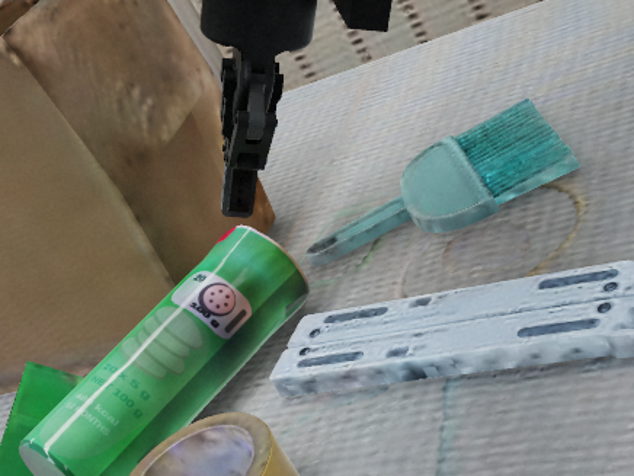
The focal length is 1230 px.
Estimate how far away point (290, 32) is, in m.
0.781
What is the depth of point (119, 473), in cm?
73.5
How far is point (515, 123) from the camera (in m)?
0.889
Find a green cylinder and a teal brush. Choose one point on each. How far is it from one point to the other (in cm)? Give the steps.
Green cylinder: at (173, 341), depth ≈ 76.7 cm
Teal brush: at (466, 181), depth ≈ 85.1 cm
Gap in the image plane ≈ 22.1 cm
Depth gap = 85.1 − 76.7 = 8.4 cm
Distance = √(gap in the image plane² + depth gap²) = √(22.1² + 8.4²) = 23.6 cm
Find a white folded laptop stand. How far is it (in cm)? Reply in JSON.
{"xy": [598, 315], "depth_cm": 64.6}
